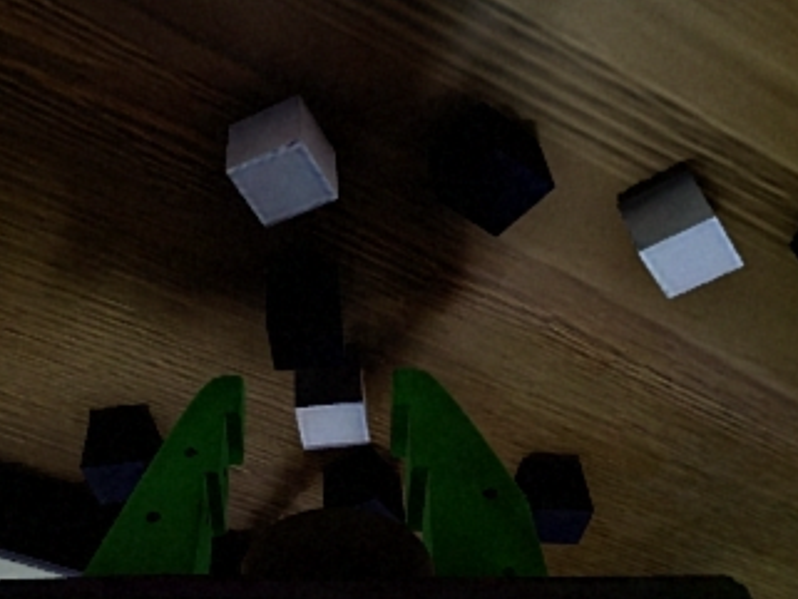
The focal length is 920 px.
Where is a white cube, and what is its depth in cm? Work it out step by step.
Position in the image: (694, 237)
Edges: (655, 186), (703, 283)
Size in pixels = sqrt((703 - 655)^2 + (283 - 186)^2) = 108 px
Physical size ≈ 1.5 cm
Depth = focal length * physical size / size in pixels = 920 * 1.5 / 108 = 12.8 cm
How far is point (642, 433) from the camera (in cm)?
16.4
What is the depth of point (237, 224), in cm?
13.5
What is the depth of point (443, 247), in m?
0.137
